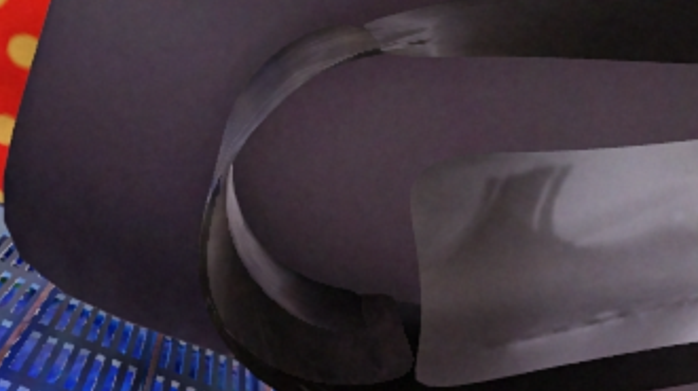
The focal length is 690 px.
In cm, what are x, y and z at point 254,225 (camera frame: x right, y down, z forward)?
(-3.0, 0.8, 22.1)

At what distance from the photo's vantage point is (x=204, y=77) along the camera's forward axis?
201mm

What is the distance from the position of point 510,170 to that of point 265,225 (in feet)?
0.322

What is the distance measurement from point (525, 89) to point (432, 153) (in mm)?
34

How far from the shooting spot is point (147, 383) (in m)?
0.342

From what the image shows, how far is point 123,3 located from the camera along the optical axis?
19.1 cm

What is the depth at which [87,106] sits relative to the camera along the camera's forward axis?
202 millimetres

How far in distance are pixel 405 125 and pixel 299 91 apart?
34mm

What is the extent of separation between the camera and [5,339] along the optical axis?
1.062ft

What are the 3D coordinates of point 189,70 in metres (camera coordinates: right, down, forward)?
(-0.047, -0.037, 0.200)

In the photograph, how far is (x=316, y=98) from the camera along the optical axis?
206 mm

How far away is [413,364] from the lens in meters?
0.203

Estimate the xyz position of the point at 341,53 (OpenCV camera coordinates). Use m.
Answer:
(-0.002, -0.034, 0.160)

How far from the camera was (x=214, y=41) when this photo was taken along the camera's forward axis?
197mm

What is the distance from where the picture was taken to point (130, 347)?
1.227ft
